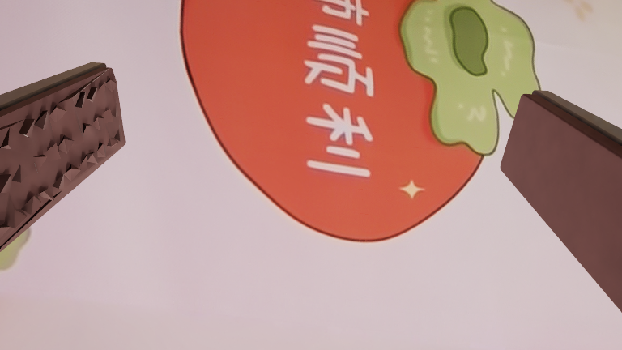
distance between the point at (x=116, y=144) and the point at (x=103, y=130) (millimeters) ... 7
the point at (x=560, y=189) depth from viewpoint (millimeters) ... 74
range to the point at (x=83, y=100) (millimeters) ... 80
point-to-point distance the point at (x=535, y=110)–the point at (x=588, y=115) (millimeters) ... 10
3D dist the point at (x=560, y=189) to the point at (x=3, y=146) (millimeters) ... 94
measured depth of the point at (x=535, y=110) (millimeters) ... 85
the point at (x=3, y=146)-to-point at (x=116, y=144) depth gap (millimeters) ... 35
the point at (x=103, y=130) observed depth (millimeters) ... 90
